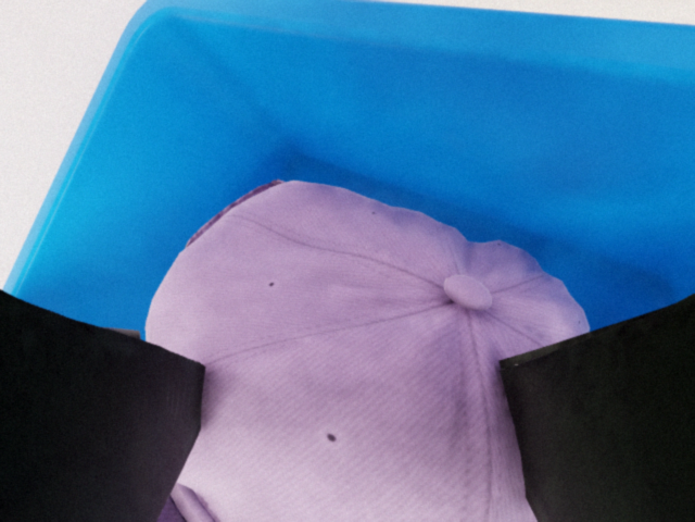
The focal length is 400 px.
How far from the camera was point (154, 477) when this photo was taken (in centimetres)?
7.4

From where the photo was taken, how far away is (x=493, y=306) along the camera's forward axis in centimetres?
11.3

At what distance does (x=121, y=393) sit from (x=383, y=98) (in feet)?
0.475

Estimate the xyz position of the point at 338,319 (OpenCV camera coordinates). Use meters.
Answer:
(-0.002, 0.015, 0.103)

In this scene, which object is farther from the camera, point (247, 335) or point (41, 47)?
point (41, 47)

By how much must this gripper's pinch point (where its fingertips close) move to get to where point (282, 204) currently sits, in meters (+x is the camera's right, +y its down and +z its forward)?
(-0.029, -0.048, 0.077)

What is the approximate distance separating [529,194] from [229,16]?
151 mm

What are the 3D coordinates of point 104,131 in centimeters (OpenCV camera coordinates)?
(-12.5, -6.7, 20.6)

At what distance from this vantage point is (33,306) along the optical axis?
0.149ft

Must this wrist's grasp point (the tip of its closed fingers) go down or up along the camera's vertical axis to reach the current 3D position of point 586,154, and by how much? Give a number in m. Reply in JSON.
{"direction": "up", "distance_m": 0.059}

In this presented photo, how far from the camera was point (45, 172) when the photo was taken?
0.319 meters

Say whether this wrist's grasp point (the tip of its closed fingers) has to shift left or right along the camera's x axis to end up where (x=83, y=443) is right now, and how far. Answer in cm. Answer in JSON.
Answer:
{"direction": "left", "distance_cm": 3.7}

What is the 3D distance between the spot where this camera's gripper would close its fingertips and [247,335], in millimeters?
29

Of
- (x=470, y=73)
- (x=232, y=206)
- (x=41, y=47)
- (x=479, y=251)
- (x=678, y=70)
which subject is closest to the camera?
(x=678, y=70)

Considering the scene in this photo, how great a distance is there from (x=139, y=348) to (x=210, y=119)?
0.209m

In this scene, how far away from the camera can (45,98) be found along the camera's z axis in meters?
0.283

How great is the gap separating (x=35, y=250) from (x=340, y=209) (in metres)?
0.160

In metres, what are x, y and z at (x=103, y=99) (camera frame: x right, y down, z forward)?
(-0.123, -0.082, 0.202)

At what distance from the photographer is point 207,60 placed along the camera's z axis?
219mm

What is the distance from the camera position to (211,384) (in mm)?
96

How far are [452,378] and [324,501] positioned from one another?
0.036 m

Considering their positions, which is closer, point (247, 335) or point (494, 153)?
point (247, 335)

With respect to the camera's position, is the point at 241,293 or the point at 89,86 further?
the point at 89,86

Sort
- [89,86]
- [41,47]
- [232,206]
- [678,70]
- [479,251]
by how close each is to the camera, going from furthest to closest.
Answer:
[89,86]
[41,47]
[232,206]
[479,251]
[678,70]

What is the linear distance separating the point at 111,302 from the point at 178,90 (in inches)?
5.13

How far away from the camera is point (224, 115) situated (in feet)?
0.820

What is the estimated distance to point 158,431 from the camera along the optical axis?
7.5 centimetres
